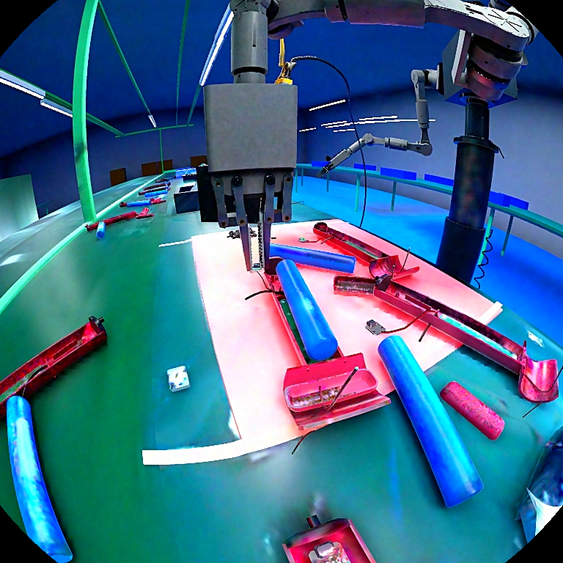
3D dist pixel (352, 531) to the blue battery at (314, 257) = 0.317m
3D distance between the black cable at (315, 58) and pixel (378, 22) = 0.360m
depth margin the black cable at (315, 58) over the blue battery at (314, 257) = 0.064m
